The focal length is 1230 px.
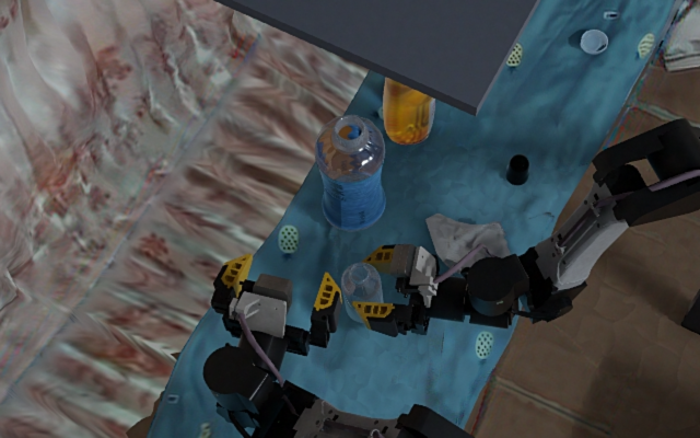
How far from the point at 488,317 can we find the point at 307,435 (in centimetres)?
31.8

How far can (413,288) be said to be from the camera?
1498 millimetres

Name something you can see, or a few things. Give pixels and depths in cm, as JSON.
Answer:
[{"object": "small clear plastic bottle", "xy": [352, 286], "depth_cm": 157.3}, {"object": "large blue-labeled plastic bottle", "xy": [350, 166], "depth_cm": 154.3}, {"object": "small black bottle cap", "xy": [514, 176], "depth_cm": 173.0}, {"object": "white round bottle cap", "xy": [586, 44], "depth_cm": 184.1}]

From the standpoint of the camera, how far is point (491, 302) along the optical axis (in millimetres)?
1474

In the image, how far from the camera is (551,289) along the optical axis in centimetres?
151.5

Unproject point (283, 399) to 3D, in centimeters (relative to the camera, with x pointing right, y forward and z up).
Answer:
(-7.6, 141.4, -20.7)

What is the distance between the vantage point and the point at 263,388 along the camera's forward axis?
1.351m

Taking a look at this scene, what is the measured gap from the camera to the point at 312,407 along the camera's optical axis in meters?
1.372

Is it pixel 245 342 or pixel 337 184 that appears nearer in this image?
pixel 245 342

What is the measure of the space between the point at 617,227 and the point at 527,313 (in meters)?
0.173

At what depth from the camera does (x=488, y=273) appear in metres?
1.483

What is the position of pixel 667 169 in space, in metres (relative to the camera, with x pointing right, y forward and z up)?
(0.358, 1.388, 0.056)

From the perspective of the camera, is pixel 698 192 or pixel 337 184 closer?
pixel 698 192

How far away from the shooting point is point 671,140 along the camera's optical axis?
138.9 centimetres

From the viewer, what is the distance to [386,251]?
1.597 m

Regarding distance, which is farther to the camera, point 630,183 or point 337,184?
point 337,184

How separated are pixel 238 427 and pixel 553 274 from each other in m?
0.429

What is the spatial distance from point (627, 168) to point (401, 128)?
0.398m
